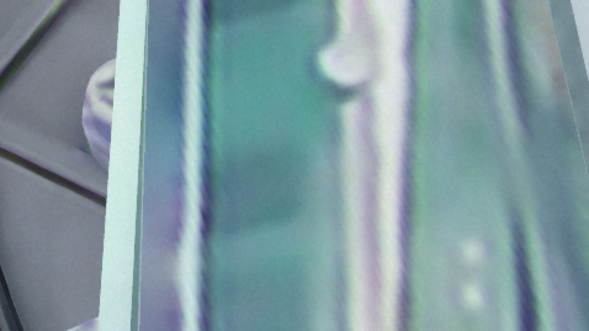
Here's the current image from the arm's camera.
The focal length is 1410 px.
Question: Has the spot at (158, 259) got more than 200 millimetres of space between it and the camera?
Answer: no

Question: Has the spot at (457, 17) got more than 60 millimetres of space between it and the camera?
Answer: yes

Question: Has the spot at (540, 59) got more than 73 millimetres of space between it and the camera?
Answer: yes

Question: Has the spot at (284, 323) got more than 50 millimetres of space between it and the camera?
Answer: yes

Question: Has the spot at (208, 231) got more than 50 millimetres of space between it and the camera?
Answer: yes

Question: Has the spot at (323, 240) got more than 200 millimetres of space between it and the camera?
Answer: no

